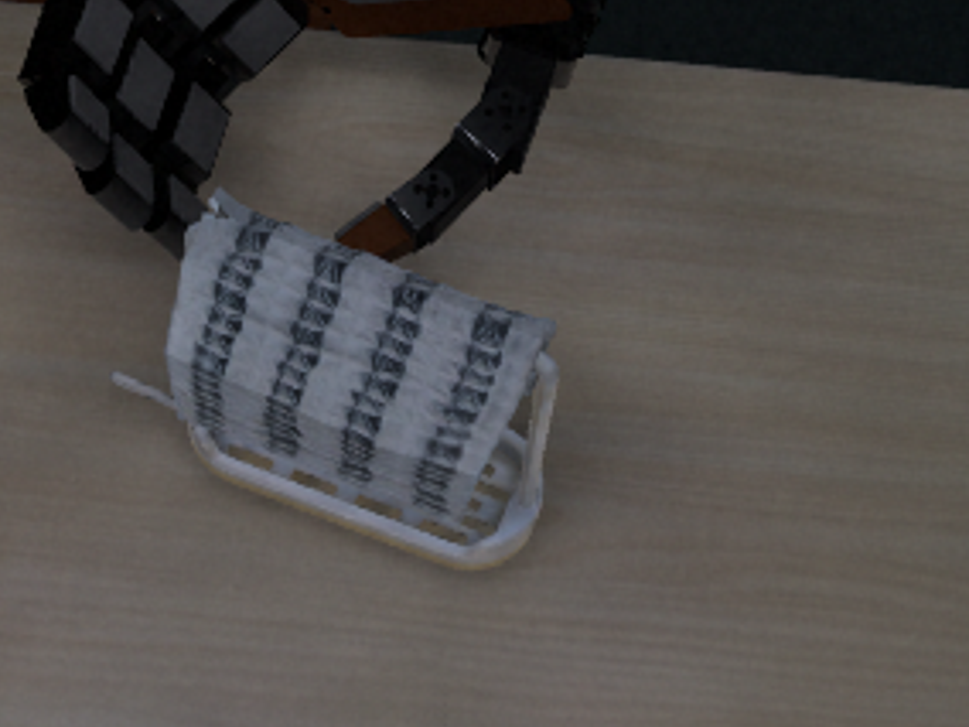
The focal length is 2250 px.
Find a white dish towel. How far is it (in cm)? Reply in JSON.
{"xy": [339, 325], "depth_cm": 87.1}
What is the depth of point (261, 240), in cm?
86.3
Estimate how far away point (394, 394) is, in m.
0.879
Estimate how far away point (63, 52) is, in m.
0.961
